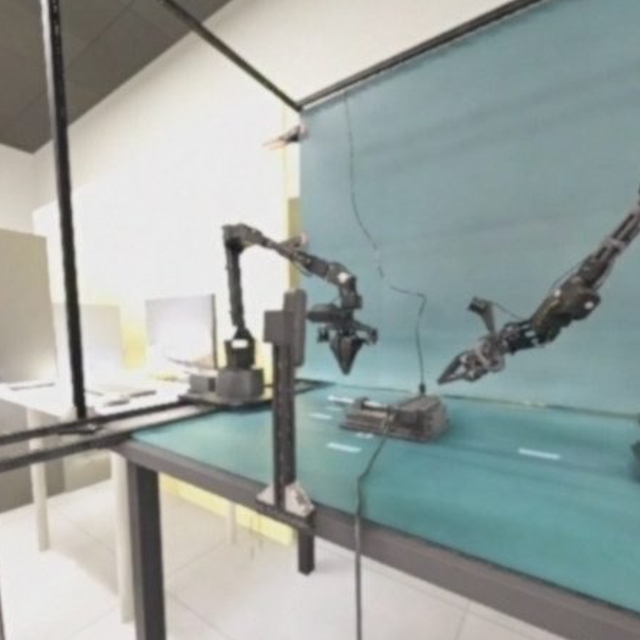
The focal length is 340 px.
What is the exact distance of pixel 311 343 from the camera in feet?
4.322

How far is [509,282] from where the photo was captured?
916 mm

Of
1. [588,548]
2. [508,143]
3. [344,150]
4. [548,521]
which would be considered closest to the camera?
[588,548]

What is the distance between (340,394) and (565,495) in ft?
2.341

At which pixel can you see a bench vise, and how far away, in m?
(373, 419), 0.675 m

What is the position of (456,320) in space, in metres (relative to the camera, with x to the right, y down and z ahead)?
(0.424, 0.018, 0.997)

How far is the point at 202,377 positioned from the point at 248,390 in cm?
17.6

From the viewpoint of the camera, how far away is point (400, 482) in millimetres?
432

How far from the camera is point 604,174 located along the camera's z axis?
0.801 m

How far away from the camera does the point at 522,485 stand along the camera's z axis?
409mm

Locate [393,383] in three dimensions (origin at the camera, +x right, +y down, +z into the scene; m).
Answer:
(0.257, 0.226, 1.086)

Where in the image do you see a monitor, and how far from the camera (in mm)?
[179, 328], 1562 mm

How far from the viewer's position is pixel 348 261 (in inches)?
48.76

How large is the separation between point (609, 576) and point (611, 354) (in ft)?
2.305

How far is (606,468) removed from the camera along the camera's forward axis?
0.450 m

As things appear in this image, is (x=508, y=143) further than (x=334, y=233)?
No

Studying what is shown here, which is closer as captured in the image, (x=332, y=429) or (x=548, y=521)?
(x=548, y=521)

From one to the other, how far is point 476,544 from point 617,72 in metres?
1.062

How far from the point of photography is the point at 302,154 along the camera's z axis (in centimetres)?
136.7
